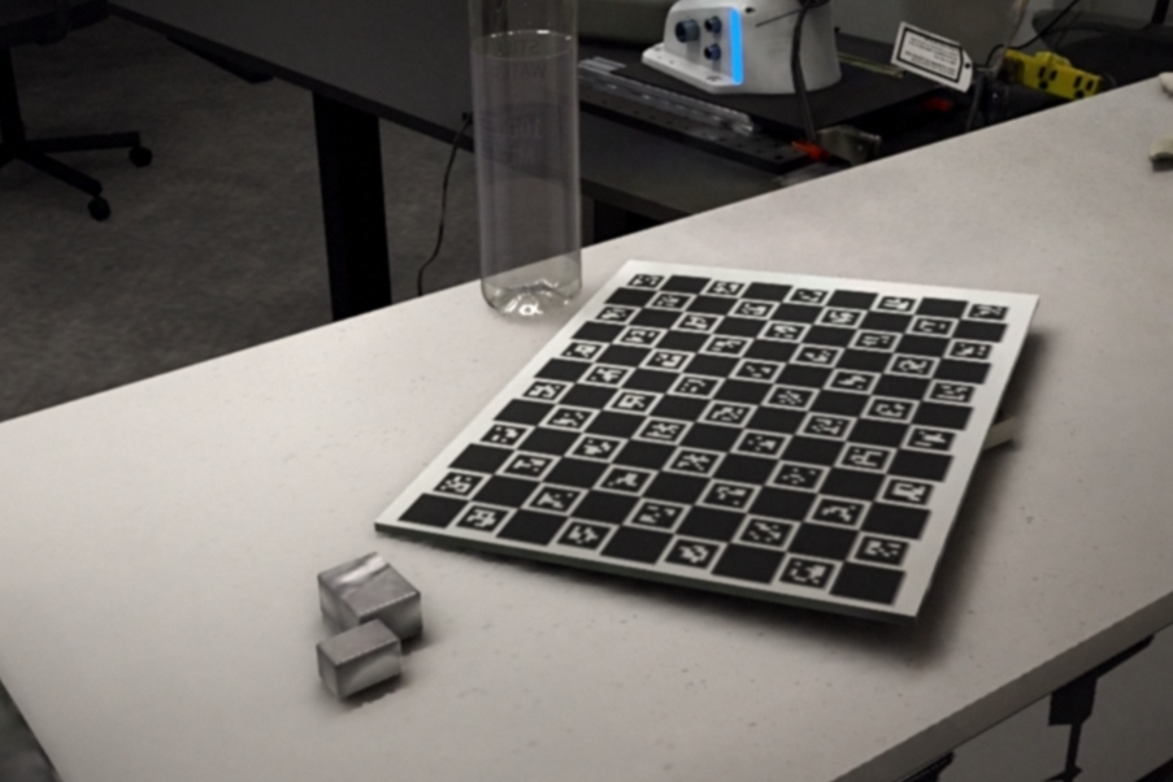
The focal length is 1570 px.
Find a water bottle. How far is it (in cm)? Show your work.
Position in the image: (521, 103)
Opposite edges: (472, 119), (579, 116)
Apparent size = sqrt((579 - 472)^2 + (119 - 116)^2) = 107 px
Actual size: about 7.1 cm
Distance = focal length * actual size / apparent size = 1570 * 7.1 / 107 = 104.2 cm
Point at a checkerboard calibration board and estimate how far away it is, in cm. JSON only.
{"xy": [608, 463], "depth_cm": 90.0}
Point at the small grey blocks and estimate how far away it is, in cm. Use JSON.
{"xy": [355, 663], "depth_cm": 73.4}
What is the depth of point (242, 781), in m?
0.69
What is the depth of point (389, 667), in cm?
74.7
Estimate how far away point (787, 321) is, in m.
1.05
